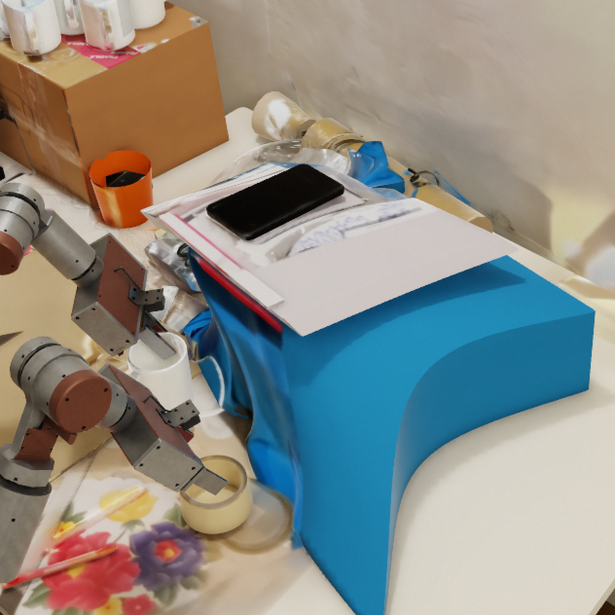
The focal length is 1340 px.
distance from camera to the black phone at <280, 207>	1.9 meters.
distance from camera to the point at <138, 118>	2.3 meters.
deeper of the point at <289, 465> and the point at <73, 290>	The point at <73, 290>.
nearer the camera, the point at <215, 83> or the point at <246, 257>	The point at <246, 257>.
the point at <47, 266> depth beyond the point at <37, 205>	0.5 meters.
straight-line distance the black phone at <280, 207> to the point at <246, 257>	0.1 meters.
